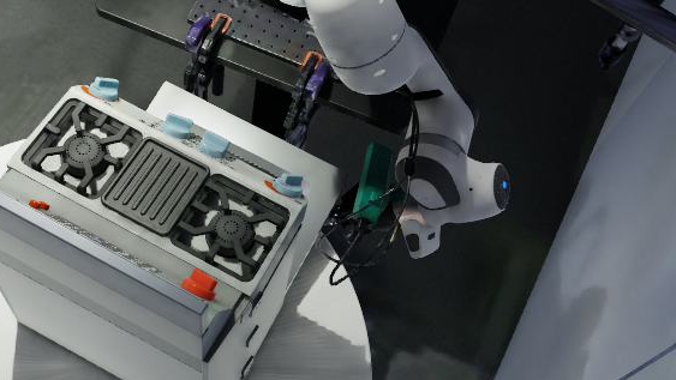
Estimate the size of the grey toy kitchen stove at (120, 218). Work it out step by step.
Actual size ~ 46.1 cm
Edges: (9, 160), (283, 303)
Apparent size = sqrt((283 - 9)**2 + (303 - 160)**2) = 309 px
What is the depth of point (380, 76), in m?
1.106
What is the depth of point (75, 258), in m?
0.992
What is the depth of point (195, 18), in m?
1.611
